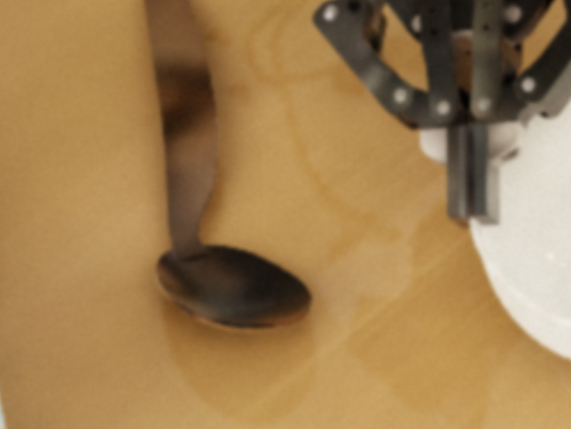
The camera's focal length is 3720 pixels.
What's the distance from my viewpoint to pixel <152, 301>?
1.57 metres
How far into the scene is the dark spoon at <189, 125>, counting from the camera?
1.61 metres
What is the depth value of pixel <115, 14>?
1.67 metres
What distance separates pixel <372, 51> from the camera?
1.50 metres
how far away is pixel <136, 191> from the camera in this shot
1.61 metres
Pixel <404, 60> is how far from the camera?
1.64 metres
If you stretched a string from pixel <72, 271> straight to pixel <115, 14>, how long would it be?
0.14 metres
